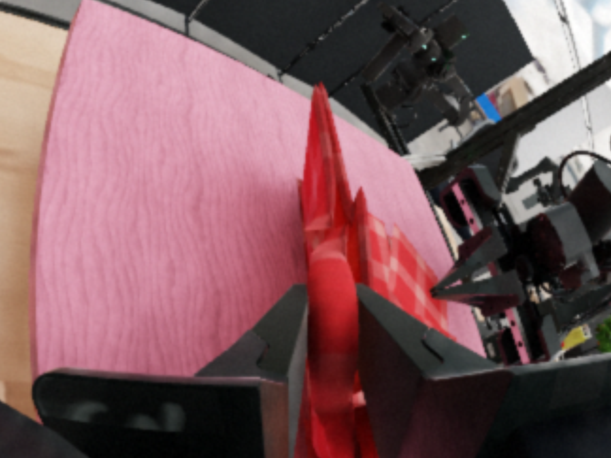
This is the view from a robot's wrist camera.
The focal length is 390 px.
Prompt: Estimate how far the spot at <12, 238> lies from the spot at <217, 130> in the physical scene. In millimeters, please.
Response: Around 146mm

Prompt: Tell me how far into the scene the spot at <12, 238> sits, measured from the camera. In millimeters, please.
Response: Around 190mm

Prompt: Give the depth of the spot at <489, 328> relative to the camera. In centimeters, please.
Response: Around 68.1cm

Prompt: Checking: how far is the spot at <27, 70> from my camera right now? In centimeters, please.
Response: Around 25.0cm

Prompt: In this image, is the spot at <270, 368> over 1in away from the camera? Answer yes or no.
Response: Yes

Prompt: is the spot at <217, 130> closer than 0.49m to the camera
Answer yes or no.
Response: Yes

